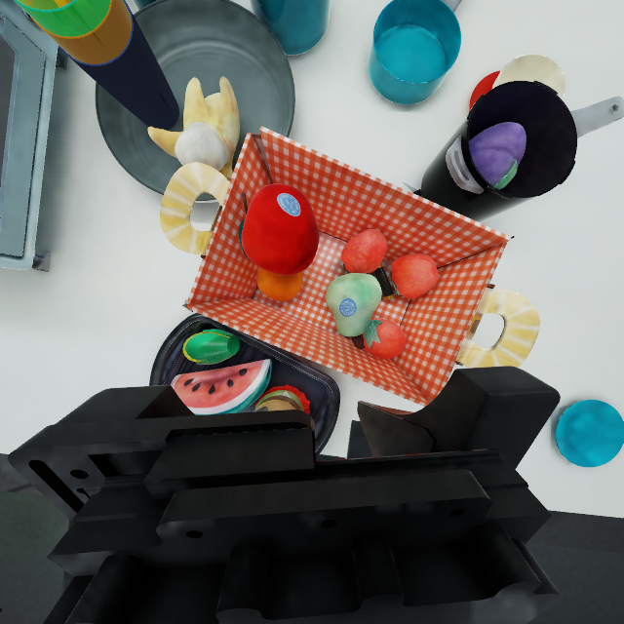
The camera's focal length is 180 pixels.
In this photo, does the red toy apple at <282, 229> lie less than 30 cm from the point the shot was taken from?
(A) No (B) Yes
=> B
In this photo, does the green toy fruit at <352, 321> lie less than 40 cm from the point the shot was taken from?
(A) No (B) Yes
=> B
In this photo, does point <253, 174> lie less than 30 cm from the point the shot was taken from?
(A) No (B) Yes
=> B
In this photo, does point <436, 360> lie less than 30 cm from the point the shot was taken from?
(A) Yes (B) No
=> A
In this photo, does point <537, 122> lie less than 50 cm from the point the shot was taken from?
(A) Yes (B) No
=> A
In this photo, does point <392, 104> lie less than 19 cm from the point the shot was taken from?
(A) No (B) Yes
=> A
